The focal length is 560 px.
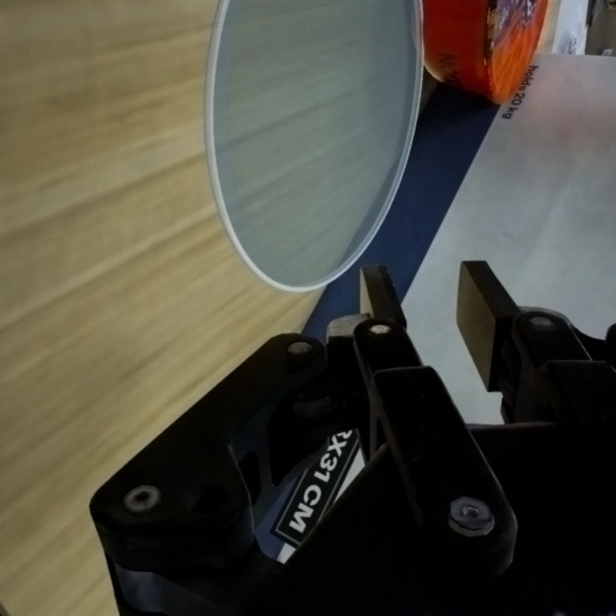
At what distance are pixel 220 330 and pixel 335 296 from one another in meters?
0.122

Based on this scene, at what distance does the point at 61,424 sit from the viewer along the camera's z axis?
271mm

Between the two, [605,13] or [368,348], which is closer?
[368,348]

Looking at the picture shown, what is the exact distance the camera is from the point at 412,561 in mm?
74

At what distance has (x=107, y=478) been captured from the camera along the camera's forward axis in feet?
1.011

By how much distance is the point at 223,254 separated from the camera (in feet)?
1.103

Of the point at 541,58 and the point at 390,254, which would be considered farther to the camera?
the point at 541,58

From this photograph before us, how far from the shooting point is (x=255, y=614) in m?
0.072

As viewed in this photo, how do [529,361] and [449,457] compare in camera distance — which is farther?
[529,361]

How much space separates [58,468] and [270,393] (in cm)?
21.6

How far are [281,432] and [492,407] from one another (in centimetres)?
27.0

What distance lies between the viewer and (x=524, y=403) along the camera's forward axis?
0.116 meters

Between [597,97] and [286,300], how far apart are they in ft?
0.990

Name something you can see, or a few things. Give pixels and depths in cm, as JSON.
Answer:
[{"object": "glass turntable plate", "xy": [299, 208], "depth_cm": 36.4}]

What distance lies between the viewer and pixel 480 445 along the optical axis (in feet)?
0.306

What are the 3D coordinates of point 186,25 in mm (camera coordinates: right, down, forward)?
(-57, -133, 265)

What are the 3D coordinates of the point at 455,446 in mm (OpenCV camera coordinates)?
(22, 21, 84)

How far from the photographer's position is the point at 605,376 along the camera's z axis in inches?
3.86
